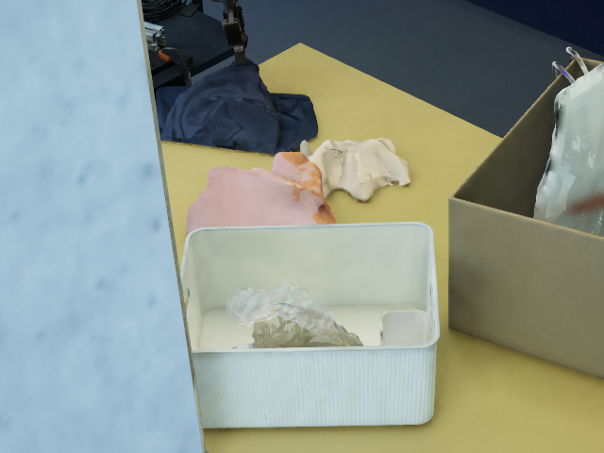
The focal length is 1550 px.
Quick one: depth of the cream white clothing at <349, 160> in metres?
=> The estimated depth of the cream white clothing at <349, 160> from the camera is 2.77 metres.
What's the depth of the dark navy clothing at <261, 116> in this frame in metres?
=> The distance from the camera to the dark navy clothing at <261, 116> comes out to 2.89 metres.
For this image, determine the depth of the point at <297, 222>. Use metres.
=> The distance between the lens and the point at <297, 222> is 2.60 metres.
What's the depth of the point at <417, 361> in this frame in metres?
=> The point at <417, 361> sits 2.18 metres from the camera.
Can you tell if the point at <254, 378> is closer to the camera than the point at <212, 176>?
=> yes
